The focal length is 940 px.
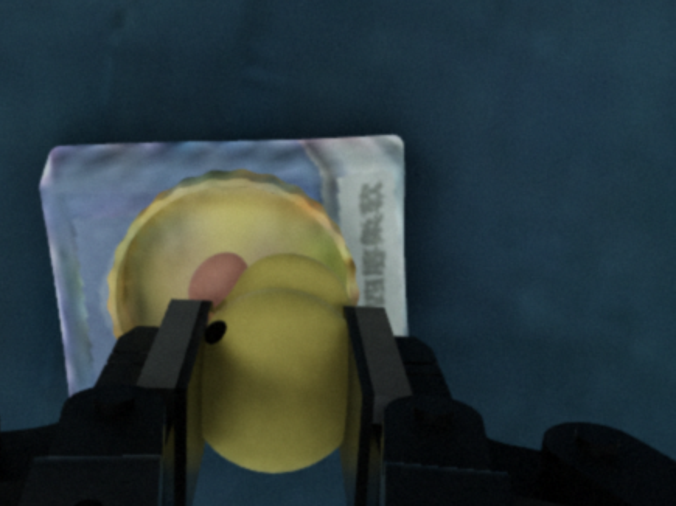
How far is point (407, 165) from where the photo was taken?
0.207 m

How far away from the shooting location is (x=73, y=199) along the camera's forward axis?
0.181m

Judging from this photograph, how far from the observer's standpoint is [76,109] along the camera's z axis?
19.9cm

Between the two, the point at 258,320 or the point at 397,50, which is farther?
the point at 397,50

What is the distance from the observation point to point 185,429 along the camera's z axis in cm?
12.1

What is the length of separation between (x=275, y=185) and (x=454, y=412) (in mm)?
70

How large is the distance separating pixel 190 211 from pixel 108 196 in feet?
0.053

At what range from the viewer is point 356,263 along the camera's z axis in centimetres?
18.9

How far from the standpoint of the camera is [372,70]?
20.1 cm

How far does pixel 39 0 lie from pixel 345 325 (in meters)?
0.100

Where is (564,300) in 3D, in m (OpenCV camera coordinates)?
(0.053, 0.011, 0.219)

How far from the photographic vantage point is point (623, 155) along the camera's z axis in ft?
0.689

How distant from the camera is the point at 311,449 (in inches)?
5.58

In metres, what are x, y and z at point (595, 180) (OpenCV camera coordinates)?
(0.058, -0.016, 0.211)

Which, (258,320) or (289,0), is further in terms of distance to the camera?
(289,0)

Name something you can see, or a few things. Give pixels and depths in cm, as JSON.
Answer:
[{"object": "yellow duck", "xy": [250, 342], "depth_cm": 13.8}]

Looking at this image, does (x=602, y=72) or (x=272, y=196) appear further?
(x=602, y=72)
